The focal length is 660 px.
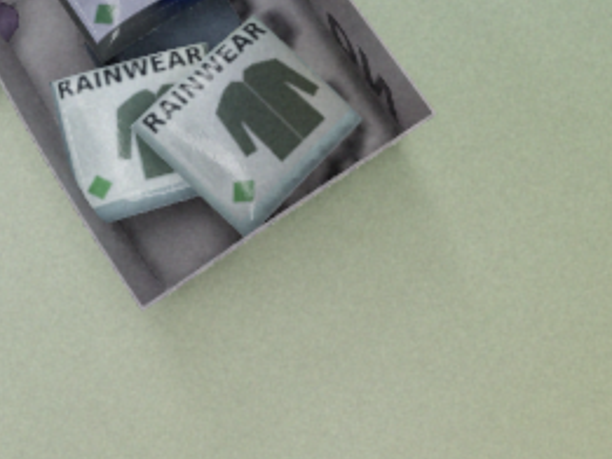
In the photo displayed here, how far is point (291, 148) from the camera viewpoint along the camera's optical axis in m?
0.510

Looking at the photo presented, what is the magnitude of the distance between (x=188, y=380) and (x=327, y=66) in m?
0.323

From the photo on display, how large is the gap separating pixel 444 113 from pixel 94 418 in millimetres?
450

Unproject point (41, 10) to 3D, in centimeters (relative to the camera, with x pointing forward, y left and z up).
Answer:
(58.9, 26.3, 21.5)

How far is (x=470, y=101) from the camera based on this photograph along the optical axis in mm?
640

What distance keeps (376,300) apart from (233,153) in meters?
0.215

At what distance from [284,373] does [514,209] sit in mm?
281

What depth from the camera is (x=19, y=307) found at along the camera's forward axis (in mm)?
580

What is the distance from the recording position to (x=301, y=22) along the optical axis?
0.614 meters

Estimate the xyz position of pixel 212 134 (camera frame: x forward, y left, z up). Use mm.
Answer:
(498, 72, 73)

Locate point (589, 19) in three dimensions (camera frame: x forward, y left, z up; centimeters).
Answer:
(66.2, -31.3, 23.9)

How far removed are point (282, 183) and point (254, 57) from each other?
0.347ft

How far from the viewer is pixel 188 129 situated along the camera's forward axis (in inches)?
19.51

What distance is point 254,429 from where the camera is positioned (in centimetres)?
60.2

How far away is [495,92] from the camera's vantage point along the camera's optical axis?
25.35 inches

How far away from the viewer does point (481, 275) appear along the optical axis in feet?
2.082

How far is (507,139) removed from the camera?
64.3cm

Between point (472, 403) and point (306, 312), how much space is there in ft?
0.635
